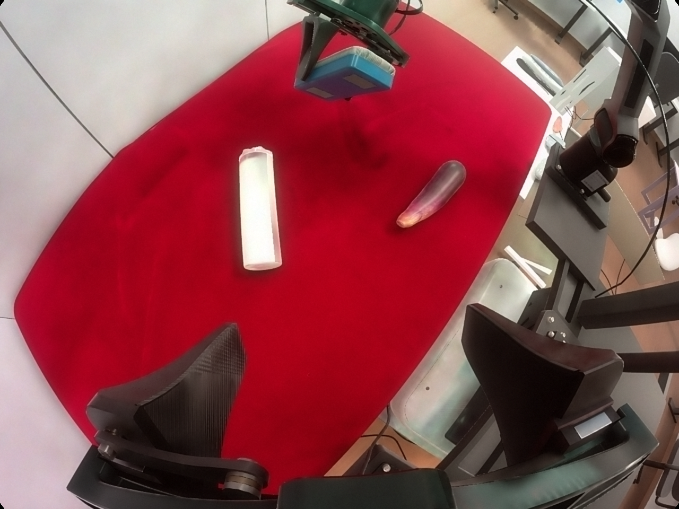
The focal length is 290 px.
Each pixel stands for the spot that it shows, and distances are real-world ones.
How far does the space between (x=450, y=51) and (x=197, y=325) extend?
30.40 inches

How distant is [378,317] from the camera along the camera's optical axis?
1.253ft

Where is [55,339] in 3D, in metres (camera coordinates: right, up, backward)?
(-0.474, -0.142, -0.304)

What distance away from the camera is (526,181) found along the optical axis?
974mm

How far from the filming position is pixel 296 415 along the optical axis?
1.109 ft

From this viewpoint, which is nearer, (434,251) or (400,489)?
(400,489)

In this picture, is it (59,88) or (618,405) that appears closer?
(59,88)

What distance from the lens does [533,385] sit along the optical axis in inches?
2.59

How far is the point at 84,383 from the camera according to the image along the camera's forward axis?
11.73 inches

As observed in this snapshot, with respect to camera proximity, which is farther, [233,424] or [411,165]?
[411,165]

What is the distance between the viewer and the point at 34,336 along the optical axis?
294mm

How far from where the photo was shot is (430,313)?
39.2 centimetres

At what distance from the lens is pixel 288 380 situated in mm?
349

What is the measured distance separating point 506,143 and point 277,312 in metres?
0.53

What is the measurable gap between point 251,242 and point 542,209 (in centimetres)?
45.7

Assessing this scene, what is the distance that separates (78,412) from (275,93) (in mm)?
646

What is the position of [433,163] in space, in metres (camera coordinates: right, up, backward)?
(0.156, 0.152, -0.452)
